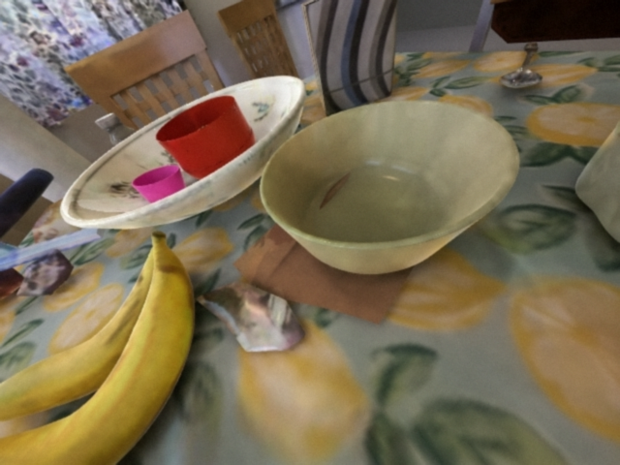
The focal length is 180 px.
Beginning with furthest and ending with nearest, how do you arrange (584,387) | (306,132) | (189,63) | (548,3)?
(189,63) → (548,3) → (306,132) → (584,387)

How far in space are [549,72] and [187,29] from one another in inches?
35.41

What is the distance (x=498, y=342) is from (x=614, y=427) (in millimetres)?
39

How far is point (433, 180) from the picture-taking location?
151mm

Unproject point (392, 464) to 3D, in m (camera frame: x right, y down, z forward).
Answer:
(0.038, 0.106, 0.084)

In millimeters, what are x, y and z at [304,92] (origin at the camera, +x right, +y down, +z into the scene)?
(-6, -160, 211)

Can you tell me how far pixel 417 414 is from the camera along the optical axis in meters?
0.091

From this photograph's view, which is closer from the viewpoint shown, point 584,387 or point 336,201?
point 584,387

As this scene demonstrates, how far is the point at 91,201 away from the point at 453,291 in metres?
0.393

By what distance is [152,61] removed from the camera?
23.38 inches

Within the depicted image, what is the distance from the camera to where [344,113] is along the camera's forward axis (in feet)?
0.543

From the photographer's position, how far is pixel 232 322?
13.6 cm

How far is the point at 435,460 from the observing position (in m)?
0.082

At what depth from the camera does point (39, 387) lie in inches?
4.67

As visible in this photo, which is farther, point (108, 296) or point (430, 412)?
point (108, 296)

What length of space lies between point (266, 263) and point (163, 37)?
87.1cm

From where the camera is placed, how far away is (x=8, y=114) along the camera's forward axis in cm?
28.9

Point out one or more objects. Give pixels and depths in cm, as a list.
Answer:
- beige bowl (444, 189): 14.0 cm
- metal spoon (519, 75): 23.7 cm
- bananas (127, 360): 11.2 cm
- chair (157, 44): 58.1 cm
